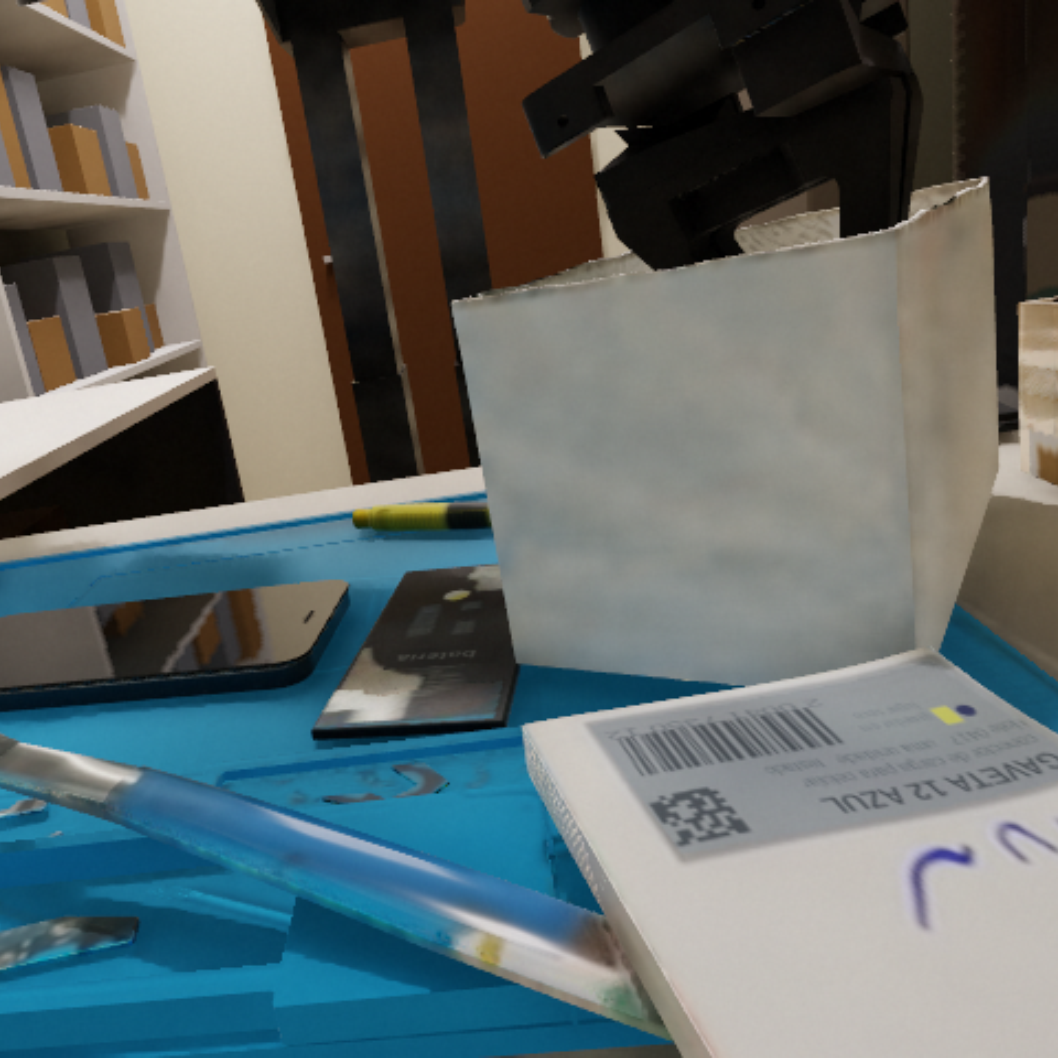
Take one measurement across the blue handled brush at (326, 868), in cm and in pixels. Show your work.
Actual size ≈ 1.3 cm
Edges: (314, 903), (342, 826)
Size in pixels = sqrt((342 - 314)^2 + (903 - 826)^2) = 82 px
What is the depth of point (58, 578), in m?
0.418
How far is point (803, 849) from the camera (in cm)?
12.9
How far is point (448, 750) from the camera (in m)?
0.218
